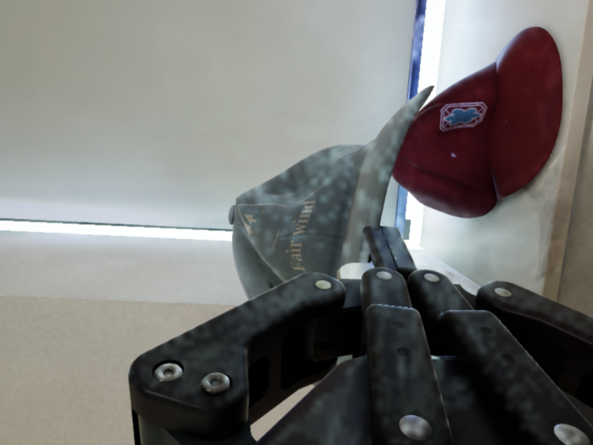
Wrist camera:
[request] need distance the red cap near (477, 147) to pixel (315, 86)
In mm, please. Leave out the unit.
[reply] 334
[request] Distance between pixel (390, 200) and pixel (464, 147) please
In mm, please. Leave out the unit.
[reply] 275
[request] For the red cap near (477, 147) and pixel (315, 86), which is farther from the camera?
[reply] pixel (315, 86)
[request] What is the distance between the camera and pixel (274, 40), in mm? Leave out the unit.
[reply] 780
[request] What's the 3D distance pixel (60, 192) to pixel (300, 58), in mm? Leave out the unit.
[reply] 484
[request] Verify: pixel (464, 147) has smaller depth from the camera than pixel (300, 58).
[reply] Yep
